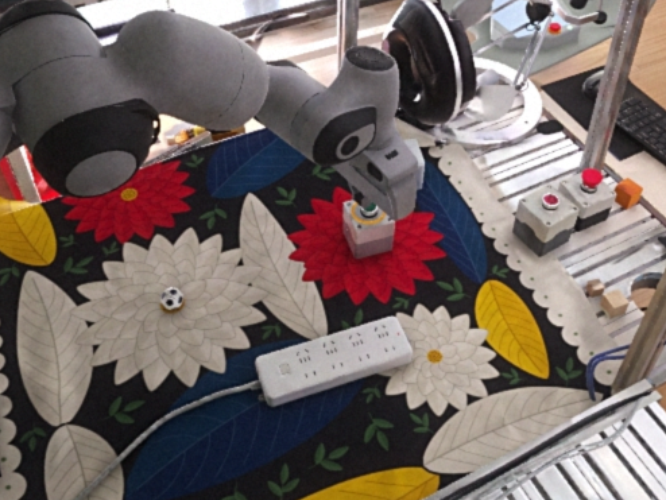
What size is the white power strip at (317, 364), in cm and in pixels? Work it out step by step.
True size: about 24.6 cm
Endpoints: (250, 386), (408, 335)
Size in the image = sqrt((408 - 250)^2 + (386 - 335)^2) = 166 px
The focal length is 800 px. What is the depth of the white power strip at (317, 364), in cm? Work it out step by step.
Distance = focal length * true size / size in the image = 800 * 24.6 / 166 = 118.6 cm
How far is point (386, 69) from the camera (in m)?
1.080
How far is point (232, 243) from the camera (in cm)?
137.1
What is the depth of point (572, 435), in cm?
106.2
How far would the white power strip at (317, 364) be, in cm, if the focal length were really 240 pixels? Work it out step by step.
Distance = focal length * true size / size in the image = 240 * 24.6 / 166 = 35.6 cm
